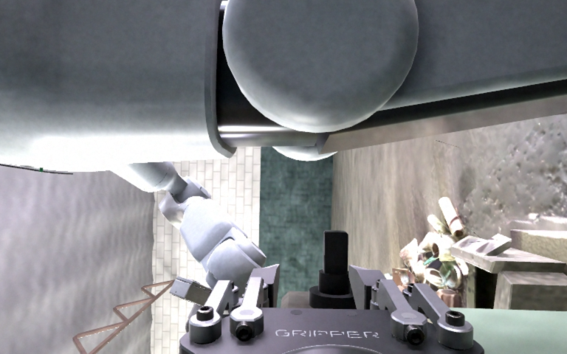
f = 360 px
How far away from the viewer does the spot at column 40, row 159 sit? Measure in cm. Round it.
Approximately 33 cm
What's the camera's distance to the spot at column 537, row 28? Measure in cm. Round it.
Approximately 28 cm
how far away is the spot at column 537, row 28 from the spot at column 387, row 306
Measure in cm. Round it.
Approximately 26 cm
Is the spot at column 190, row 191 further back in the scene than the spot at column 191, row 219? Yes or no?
Yes
